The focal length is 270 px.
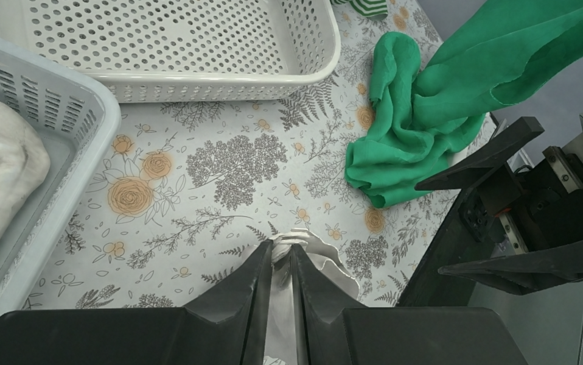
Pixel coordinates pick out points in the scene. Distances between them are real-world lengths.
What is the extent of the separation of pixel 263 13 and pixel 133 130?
0.880 ft

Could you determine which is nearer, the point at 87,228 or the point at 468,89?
the point at 87,228

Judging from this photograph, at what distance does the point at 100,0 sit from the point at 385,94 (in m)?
0.397

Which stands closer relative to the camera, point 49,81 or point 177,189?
point 49,81

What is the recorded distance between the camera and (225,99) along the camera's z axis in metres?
0.337

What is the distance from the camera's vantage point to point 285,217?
1.168ft

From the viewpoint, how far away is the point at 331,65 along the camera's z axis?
330 mm

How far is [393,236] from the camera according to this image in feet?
1.423

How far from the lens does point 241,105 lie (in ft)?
1.198

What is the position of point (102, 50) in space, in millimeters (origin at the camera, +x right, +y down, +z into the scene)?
(-204, -143, 300)

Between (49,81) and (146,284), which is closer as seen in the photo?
(49,81)

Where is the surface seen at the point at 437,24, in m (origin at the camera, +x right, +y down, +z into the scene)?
(0.373, -0.401, 0.687)

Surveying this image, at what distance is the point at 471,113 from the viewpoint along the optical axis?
1.218ft

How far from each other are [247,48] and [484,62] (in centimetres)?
33.3

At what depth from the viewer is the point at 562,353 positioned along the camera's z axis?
0.574 m

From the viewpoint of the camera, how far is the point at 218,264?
306mm

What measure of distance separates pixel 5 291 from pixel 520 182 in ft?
1.363
